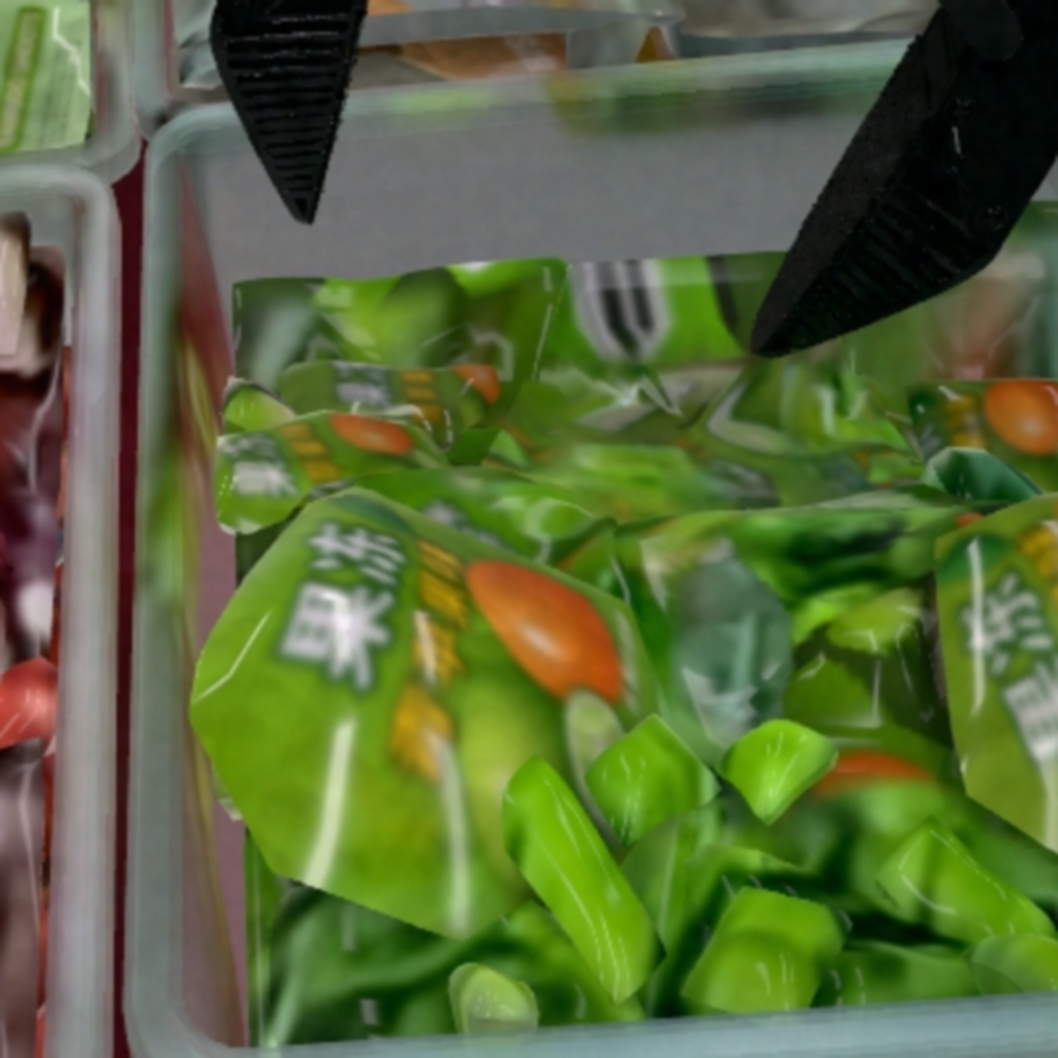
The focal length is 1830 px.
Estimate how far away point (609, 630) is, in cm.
42.4
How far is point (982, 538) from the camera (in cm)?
42.3
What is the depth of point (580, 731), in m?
0.40
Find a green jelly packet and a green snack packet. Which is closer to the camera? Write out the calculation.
Green jelly packet: pixel (292, 358), depth ≈ 53.9 cm
Green snack packet: pixel (363, 641), depth ≈ 39.2 cm
Depths: 39.2 < 53.9
Closer to the camera: green snack packet
